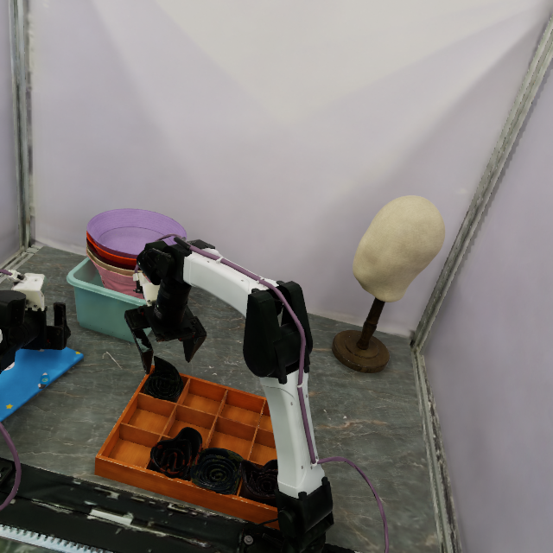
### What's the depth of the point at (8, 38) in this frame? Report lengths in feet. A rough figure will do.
4ft

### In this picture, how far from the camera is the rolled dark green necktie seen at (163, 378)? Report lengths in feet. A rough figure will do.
4ft

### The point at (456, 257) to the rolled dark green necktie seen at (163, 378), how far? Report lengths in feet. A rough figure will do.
3ft

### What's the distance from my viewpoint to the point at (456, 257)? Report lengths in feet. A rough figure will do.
5ft

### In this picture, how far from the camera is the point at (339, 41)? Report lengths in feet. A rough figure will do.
4ft

